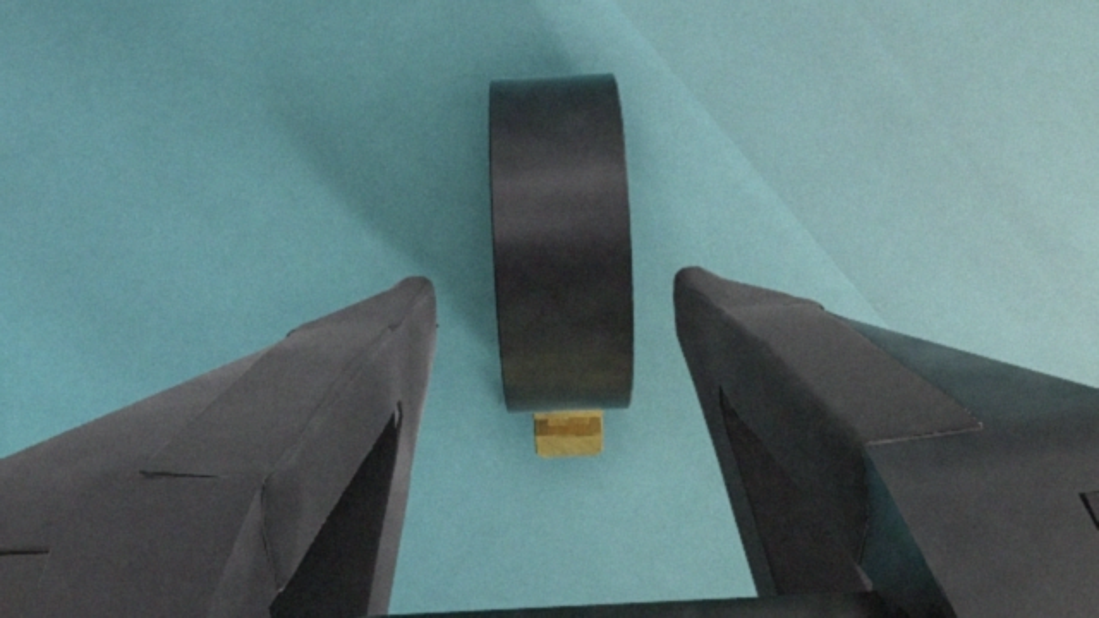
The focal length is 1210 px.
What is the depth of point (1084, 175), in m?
0.20
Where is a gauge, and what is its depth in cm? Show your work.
Pixel: (538, 272)
Opposite edges: (494, 269), (631, 262)
Size in the image = √((631 - 494)² + (269 - 262)²) = 137 px
True size ≈ 1.8 cm
Depth = focal length × true size / size in the image = 1210 × 1.8 / 137 = 15.9 cm
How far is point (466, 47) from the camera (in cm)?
19.3
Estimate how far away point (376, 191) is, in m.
0.20
